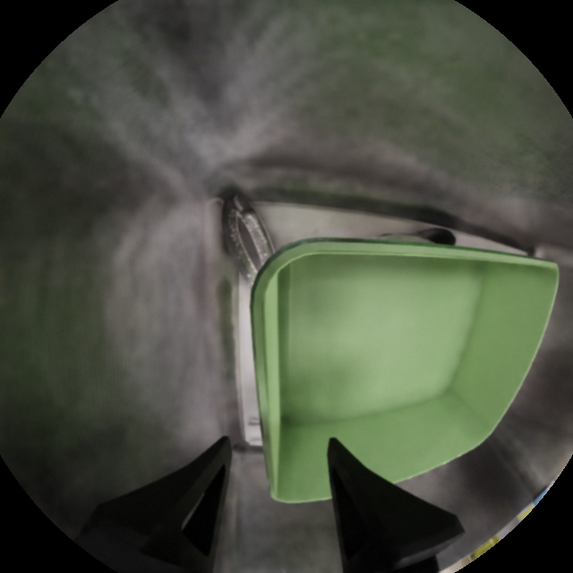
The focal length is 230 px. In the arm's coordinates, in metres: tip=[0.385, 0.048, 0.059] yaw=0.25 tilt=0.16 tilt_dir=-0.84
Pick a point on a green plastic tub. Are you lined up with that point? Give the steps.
Green plastic tub: pixel (466, 325)
Going straight down, the gripper lands at: (275, 378)
Gap right in the picture ~ 0.240 m
Gap up in the picture ~ -0.007 m, after correcting for the viewing angle (in raw pixels, the point is above the landing spot)
Picture right, in the arm's axes = (cos(yaw), sin(yaw)) = (cos(0.25), sin(0.25)) = (0.969, 0.247)
Picture up, in the arm's axes = (-sin(yaw), cos(yaw)) = (-0.247, 0.969)
Move = gap right * picture right + gap up * picture up = 0.240 * (0.969, 0.247) + (-0.007) * (-0.247, 0.969) = (0.234, 0.052) m
Goal = tip + move = (0.385, 0.048) + (0.234, 0.052) = (0.619, 0.100) m
Distance to move = sqrt(0.234**2 + 0.052**2) = 0.240 m
Lined up (within 0.02 m)? 0.240 >= 0.02, so no
